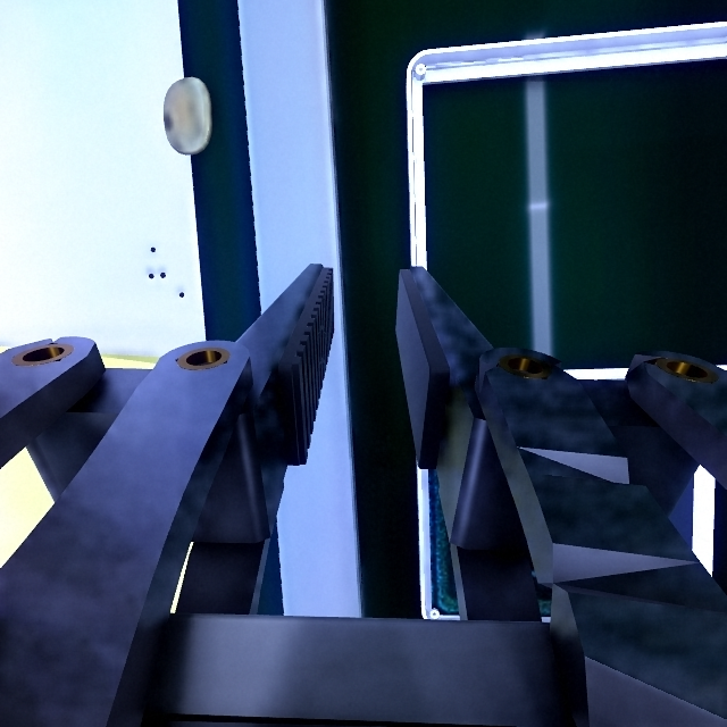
The range from the camera to pixel <610, 43> is 161 mm.
Along the camera's viewing axis, pixel <502, 201> is 175 mm out.
The picture puts pixel <626, 72> at a depth of 167 mm.
The Euclidean distance from pixel <600, 186> to pixel <152, 576> measures 215 mm.
